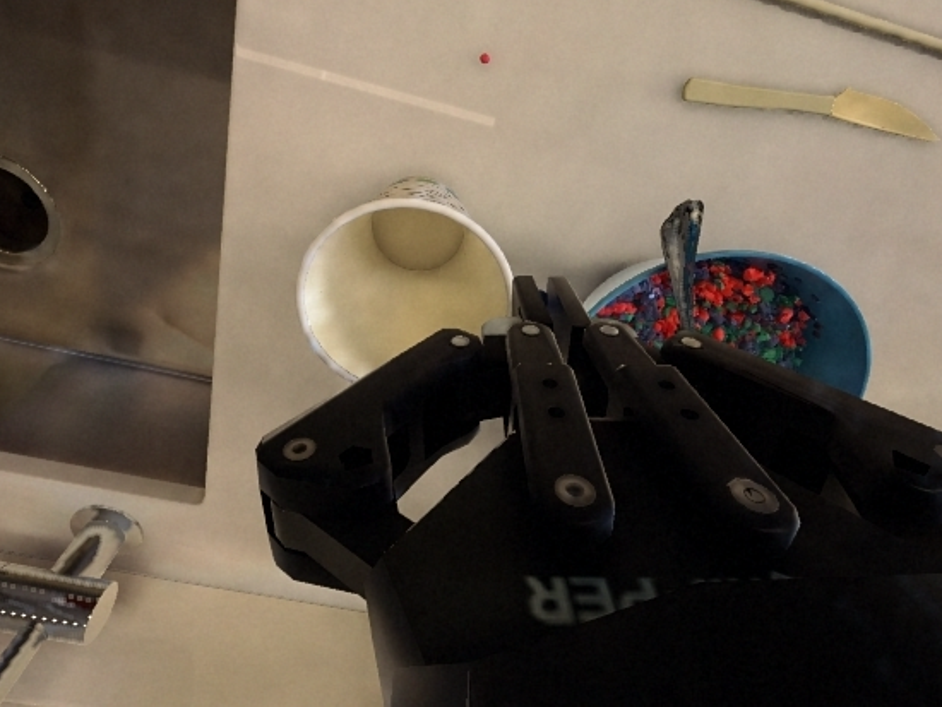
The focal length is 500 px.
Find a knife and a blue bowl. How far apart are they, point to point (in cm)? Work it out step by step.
Knife: at (881, 115), depth ≈ 27.3 cm
Blue bowl: at (819, 360), depth ≈ 29.2 cm
Offset in the image plane ≈ 13.8 cm
Depth offset = 29.2 − 27.3 = 1.9 cm
Total distance = √(offset in the image plane² + depth offset²) = √(13.8² + 1.9²) = 13.9 cm
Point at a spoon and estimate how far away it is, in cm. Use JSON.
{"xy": [677, 262], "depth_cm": 23.2}
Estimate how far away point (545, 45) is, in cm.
26.2
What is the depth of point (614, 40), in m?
0.260
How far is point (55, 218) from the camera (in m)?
0.481
